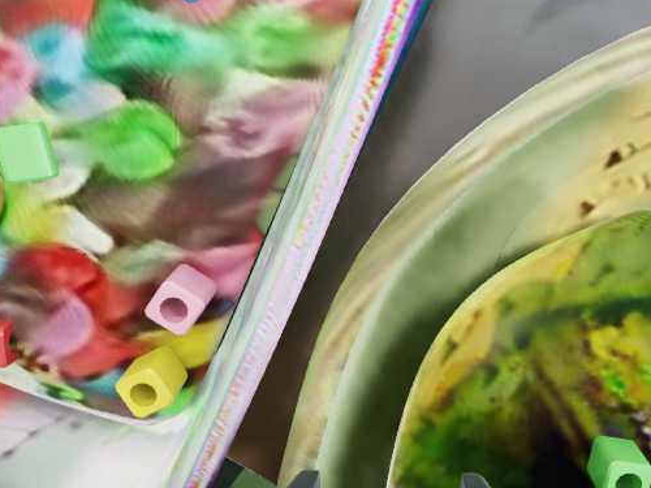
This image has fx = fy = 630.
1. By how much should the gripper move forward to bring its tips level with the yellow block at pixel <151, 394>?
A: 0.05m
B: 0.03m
A
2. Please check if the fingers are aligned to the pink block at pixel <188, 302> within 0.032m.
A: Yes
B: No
B
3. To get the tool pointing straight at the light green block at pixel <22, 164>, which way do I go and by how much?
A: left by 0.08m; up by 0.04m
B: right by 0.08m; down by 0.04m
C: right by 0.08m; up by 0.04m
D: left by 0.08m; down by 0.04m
A
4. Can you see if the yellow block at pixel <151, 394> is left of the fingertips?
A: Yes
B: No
A
